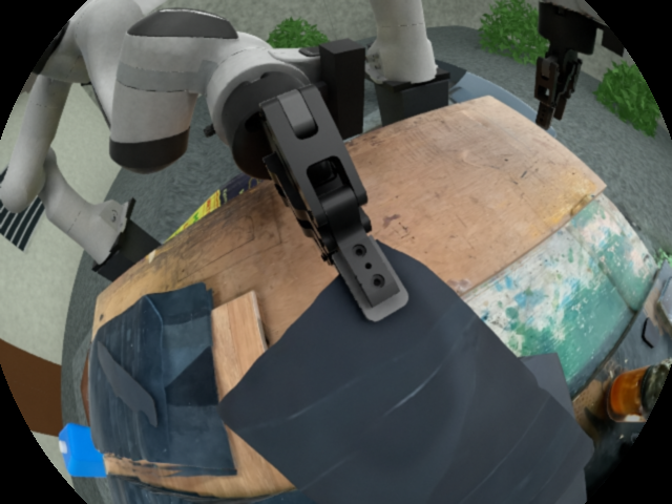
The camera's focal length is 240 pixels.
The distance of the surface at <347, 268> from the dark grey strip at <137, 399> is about 31.1 centimetres.
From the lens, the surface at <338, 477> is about 8.3 centimetres away.
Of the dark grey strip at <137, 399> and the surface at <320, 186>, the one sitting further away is the dark grey strip at <137, 399>.
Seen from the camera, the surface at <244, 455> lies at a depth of 17.4 centimetres.
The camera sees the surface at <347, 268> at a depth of 11.3 centimetres.
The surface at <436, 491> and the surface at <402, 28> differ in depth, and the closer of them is the surface at <436, 491>.
